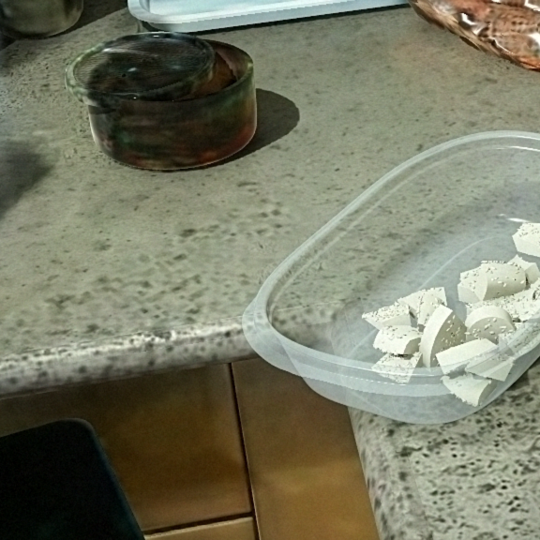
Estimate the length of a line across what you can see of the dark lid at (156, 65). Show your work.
Actual size ≈ 10.0 cm
Edge pixels: (64, 80), (216, 57)
Apparent size = √((216 − 64)² + (80 − 57)²) = 154 px
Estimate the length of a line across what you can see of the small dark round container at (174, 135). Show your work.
Actual size ≈ 10.9 cm
Edge pixels: (110, 157), (254, 76)
Apparent size = √((254 − 110)² + (157 − 76)²) = 165 px
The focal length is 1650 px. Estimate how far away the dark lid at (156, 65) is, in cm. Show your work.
Depth = focal length × actual size ÷ apparent size = 1650 × 10.0 ÷ 154 = 107.1 cm
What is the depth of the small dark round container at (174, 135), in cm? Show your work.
Depth = focal length × actual size ÷ apparent size = 1650 × 10.9 ÷ 165 = 109.0 cm
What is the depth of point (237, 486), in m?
1.019
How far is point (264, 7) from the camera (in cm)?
125.7
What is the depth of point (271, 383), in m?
0.983
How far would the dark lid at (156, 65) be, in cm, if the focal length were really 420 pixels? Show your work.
Depth = focal length × actual size ÷ apparent size = 420 × 10.0 ÷ 154 = 27.3 cm
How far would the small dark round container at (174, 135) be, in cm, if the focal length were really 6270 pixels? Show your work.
Depth = focal length × actual size ÷ apparent size = 6270 × 10.9 ÷ 165 = 414.2 cm
